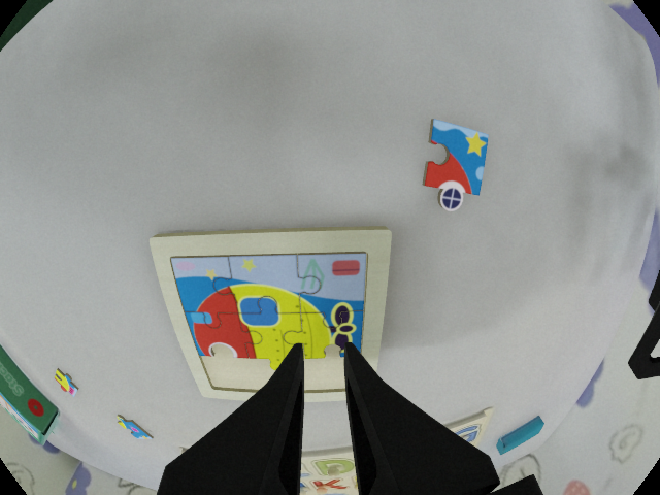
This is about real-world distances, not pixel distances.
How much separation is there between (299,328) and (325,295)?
0.022 meters

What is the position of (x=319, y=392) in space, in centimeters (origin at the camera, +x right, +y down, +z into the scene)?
(-0.6, 8.4, 14.1)

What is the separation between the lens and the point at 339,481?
0.645 feet

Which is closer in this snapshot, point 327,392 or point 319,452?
point 327,392

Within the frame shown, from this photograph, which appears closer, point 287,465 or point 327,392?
point 287,465

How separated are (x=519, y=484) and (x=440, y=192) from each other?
105 millimetres

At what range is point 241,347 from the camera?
4.91 inches

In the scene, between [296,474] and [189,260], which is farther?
[189,260]

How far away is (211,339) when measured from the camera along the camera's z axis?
0.122 m

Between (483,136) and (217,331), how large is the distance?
15.3 centimetres

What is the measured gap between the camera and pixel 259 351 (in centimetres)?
12.6

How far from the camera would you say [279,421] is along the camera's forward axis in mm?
52

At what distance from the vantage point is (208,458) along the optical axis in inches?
1.44

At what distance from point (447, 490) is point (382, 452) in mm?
17

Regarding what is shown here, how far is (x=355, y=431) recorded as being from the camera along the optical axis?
8.0 centimetres

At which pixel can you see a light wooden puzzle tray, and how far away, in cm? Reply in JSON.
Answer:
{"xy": [251, 378], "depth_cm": 13.7}

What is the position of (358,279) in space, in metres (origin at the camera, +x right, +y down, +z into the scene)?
(0.012, 0.014, 0.115)

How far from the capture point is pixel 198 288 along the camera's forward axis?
4.39 inches
